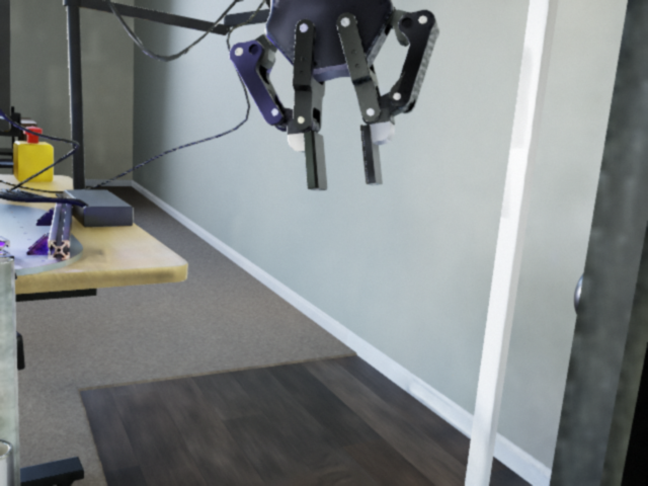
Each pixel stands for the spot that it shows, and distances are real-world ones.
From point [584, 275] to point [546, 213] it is 1.55 meters.
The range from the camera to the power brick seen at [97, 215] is 1.04 meters.
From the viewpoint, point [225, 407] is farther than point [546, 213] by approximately 0.41 meters.
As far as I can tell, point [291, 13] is 0.41 meters from the camera.
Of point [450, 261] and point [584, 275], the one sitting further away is point [450, 261].
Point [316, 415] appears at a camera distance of 2.24 meters.
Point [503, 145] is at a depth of 1.99 meters.
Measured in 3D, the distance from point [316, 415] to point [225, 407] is 0.32 meters.
